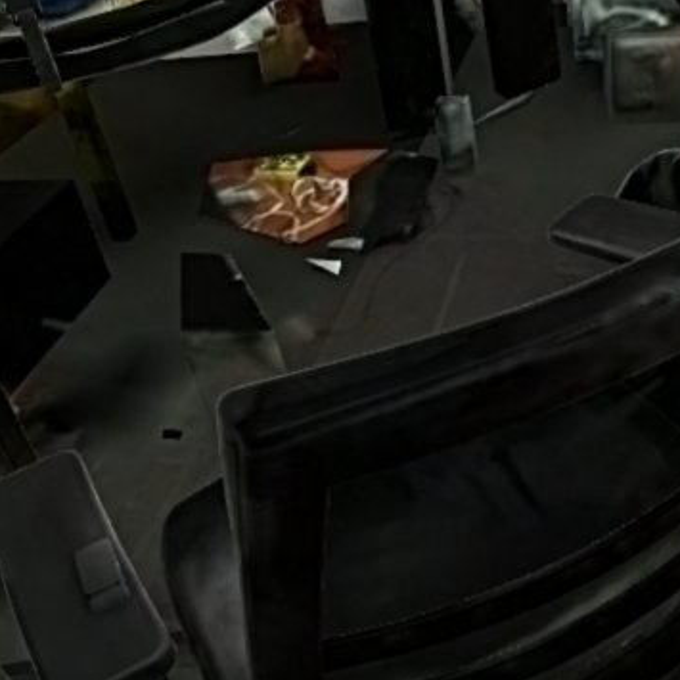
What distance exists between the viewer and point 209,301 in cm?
177.7

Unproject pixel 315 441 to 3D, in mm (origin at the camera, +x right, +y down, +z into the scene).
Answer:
(-8, 33, 298)

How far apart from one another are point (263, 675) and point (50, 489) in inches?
11.03

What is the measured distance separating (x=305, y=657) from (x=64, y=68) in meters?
0.419

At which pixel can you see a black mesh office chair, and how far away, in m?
(393, 552), 0.481 m

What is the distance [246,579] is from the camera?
1.400 ft

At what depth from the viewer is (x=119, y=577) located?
60.6 centimetres

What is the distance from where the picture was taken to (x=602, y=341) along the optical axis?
306 millimetres

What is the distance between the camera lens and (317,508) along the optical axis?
0.349 metres

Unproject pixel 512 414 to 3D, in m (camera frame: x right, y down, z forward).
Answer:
(0.064, 0.027, 0.327)

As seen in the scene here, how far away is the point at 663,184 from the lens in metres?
1.341

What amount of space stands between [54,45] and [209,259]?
179.7cm

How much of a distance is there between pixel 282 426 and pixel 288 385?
16 mm

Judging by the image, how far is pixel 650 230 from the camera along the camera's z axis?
83.3cm

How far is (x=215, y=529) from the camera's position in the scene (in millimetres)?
908
